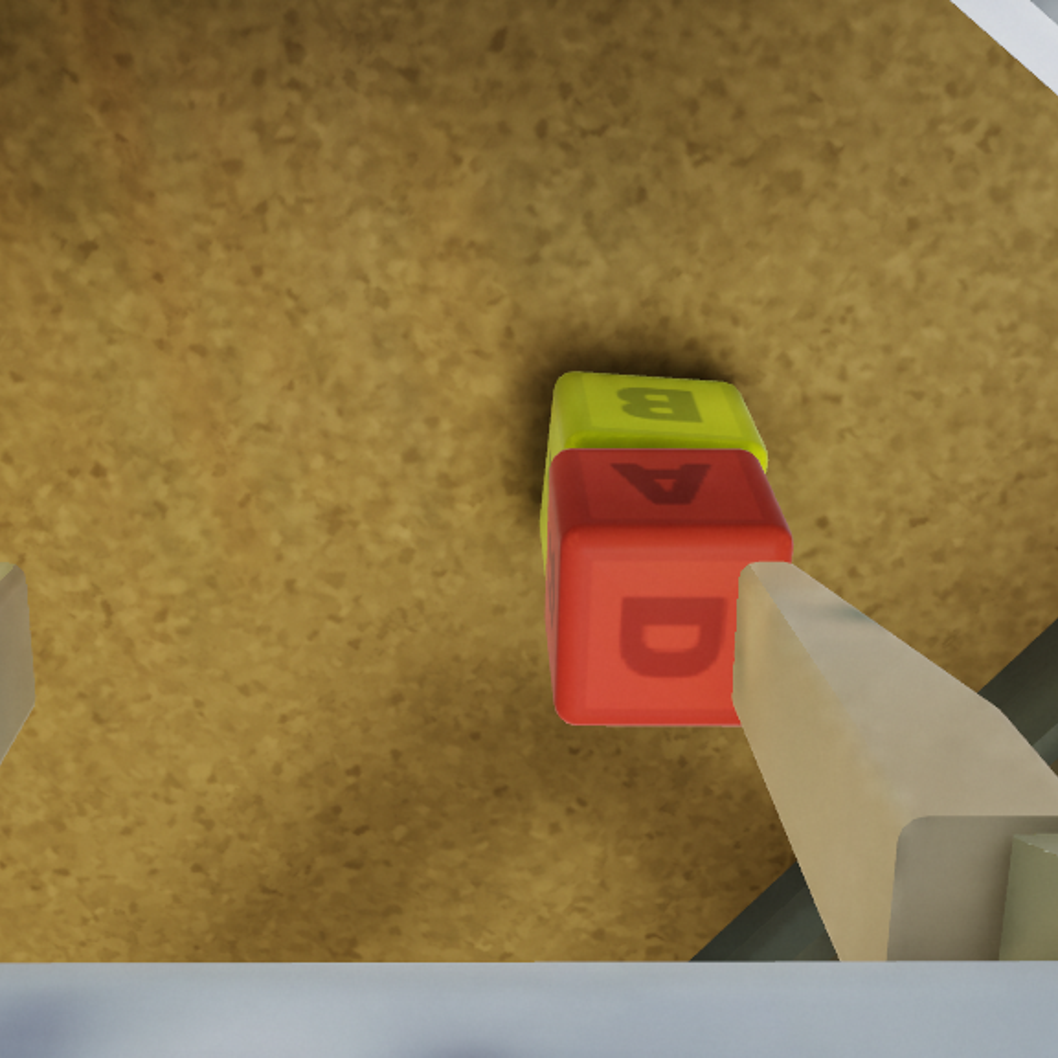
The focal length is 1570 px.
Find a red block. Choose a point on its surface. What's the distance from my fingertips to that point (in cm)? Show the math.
Where the fingertips would meet: pixel (383, 634), depth: about 17.8 cm
Red block: pixel (630, 524), depth: about 22.9 cm
Ahead = object depth - fingertip depth = 22.9 - 17.8 = 5.1 cm
Right of the fingertips: about 3.4 cm
Down from the fingertips: about -1.3 cm
Total distance = sqrt(ahead^2 + right^2 + down^2) = sqrt(5.1^2 + 3.4^2 + (-1.3)^2) = 6.3 cm
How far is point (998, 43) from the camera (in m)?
0.263
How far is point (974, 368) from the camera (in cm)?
28.7
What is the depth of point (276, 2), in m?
0.261
